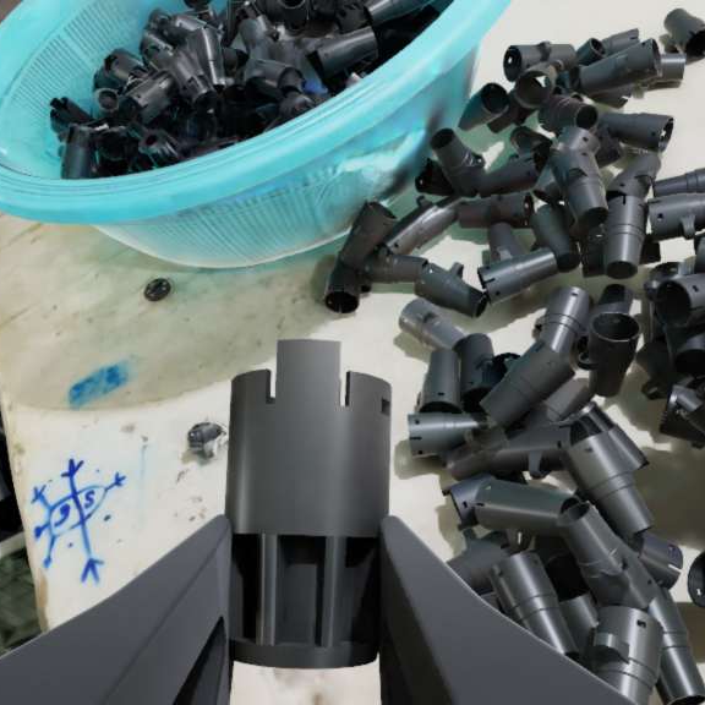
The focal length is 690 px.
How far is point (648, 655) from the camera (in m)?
0.260
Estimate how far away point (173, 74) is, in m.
0.518
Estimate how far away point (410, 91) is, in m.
0.371
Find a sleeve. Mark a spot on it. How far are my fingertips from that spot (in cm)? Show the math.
Where the fingertips would meet: at (308, 550), depth ~ 10.2 cm
Sleeve: at (644, 127), depth ~ 45.9 cm
Ahead = object depth - fingertip depth = 45.9 - 10.2 = 35.7 cm
Right of the fingertips ~ 21.2 cm
Down from the fingertips ~ -18.0 cm
Straight-line distance = sqrt(ahead**2 + right**2 + down**2) = sqrt(35.7**2 + 21.2**2 + (-18.0)**2) = 45.3 cm
